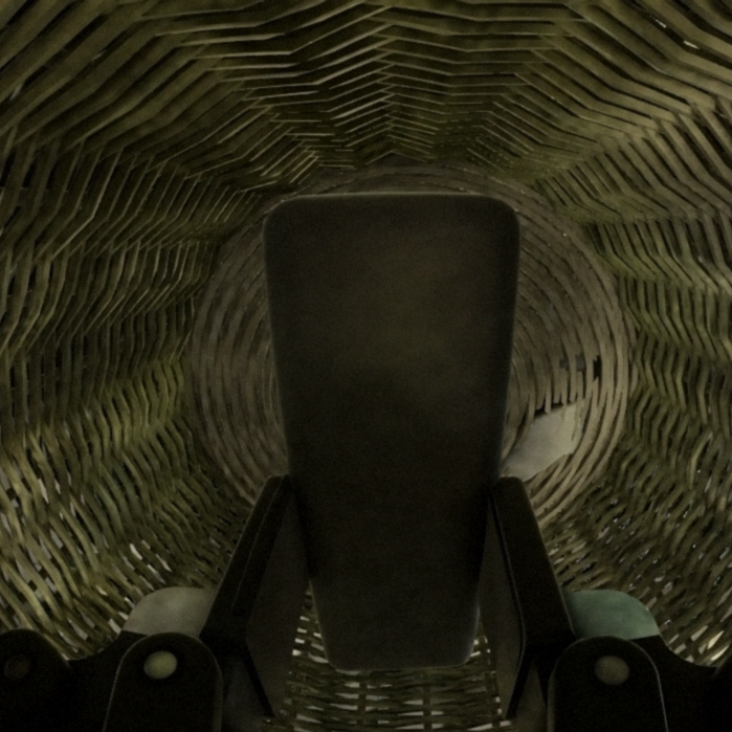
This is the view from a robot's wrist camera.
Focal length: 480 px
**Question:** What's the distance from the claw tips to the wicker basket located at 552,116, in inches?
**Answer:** approximately 3.5 inches

